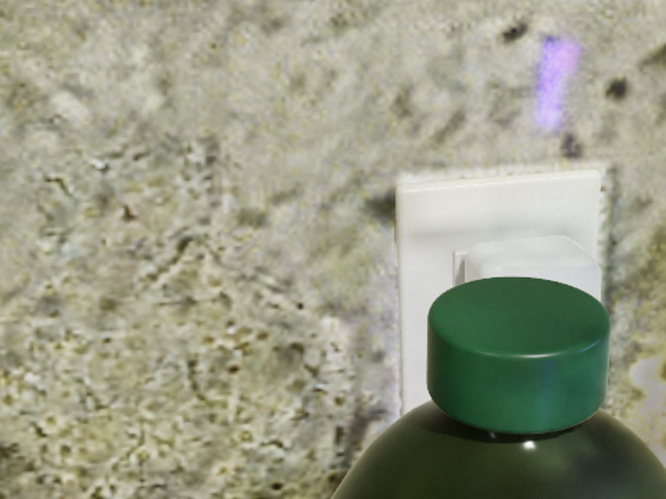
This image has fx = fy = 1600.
Prompt: Give the 3D distance separating the point at (271, 179) and the point at (378, 444). No need to be exact. Use a full sentence.
Response: A straight line from the point at (271, 179) to the point at (378, 444) would be 0.14 m long.

Prompt: Distance of the point at (561, 301) from the lens? No need to be exact. Use a full sentence.
Response: The camera is separated from the point at (561, 301) by 0.37 m.

Prompt: Find which of the point at (550, 399) and the point at (299, 430) lies farther from the camera. Use a full sentence.
Response: Checking the point at (550, 399) against the point at (299, 430), the farther from the camera turns out to be the point at (299, 430).

Prompt: Not the pixel distance, the real one: how far is the point at (561, 301) from the point at (299, 430)? No need to be exact. Use a full sentence.
Response: The distance of the point at (561, 301) from the point at (299, 430) is about 0.19 m.

Prompt: the depth at the point at (153, 187)? No need to be exact. Use a full sentence.
Response: The distance between the lens and the point at (153, 187) is 0.50 m.

Prompt: the point at (271, 179) further from lens than the point at (378, 444)
Response: Yes.

